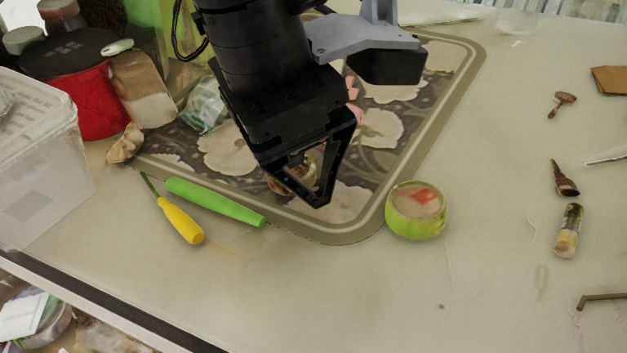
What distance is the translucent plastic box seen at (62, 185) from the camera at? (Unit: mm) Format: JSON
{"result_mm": 436}

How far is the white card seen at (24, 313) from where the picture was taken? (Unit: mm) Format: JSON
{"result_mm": 596}

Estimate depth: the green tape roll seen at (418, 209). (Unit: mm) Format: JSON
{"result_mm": 413}

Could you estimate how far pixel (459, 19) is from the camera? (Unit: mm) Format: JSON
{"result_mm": 705}

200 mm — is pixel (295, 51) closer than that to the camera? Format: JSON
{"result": false}

